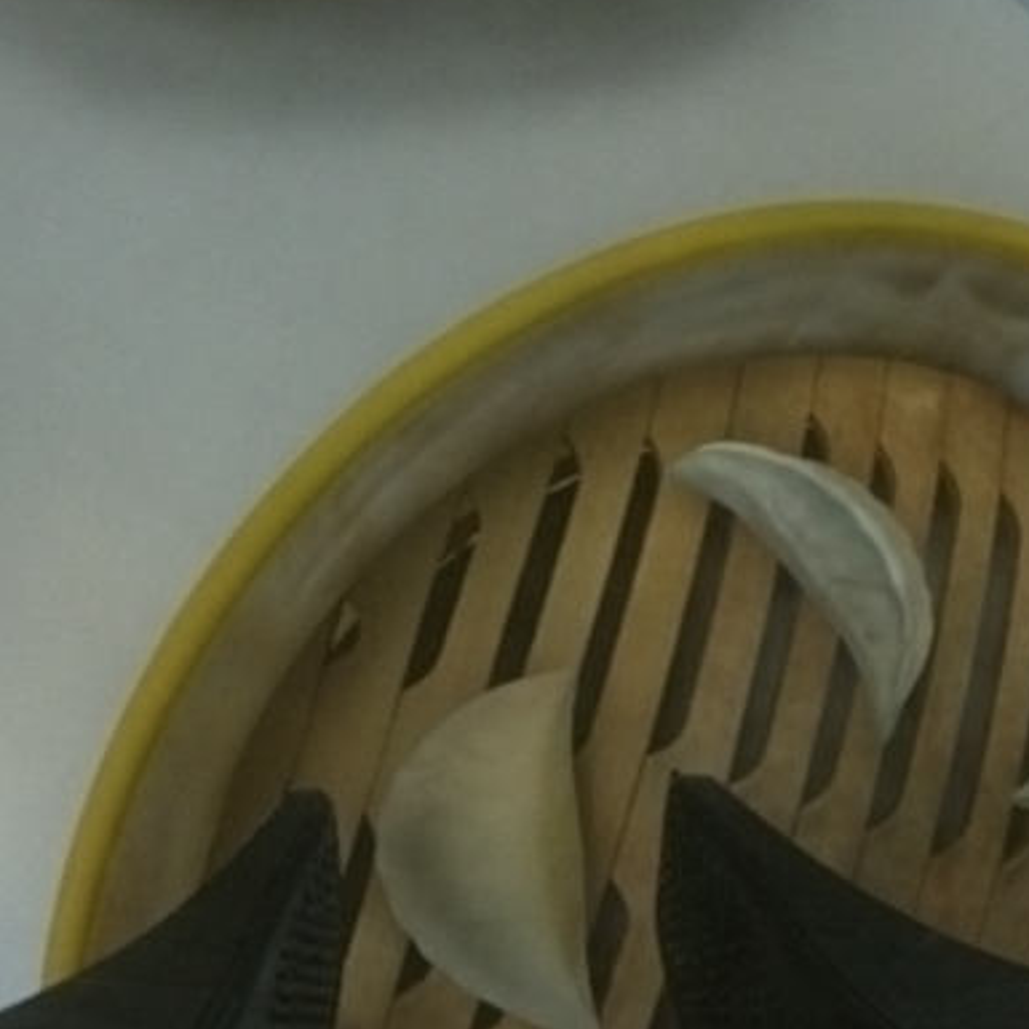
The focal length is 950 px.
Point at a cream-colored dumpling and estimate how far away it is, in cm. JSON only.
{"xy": [503, 757], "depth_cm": 13.1}
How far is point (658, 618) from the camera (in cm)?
15.4
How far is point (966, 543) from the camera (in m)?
0.15
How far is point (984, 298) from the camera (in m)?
0.13
